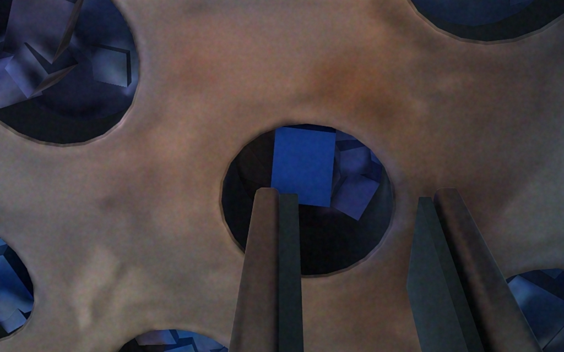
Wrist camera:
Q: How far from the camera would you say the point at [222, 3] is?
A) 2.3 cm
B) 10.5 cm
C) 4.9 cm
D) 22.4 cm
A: B) 10.5 cm
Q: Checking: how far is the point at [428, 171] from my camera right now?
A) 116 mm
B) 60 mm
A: A) 116 mm
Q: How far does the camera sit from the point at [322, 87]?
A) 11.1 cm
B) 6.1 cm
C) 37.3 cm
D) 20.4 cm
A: A) 11.1 cm
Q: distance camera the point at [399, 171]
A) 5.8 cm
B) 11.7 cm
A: B) 11.7 cm
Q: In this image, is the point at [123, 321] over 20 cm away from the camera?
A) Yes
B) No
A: B) No
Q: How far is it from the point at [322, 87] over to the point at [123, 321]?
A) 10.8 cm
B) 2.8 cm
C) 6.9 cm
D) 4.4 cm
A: C) 6.9 cm
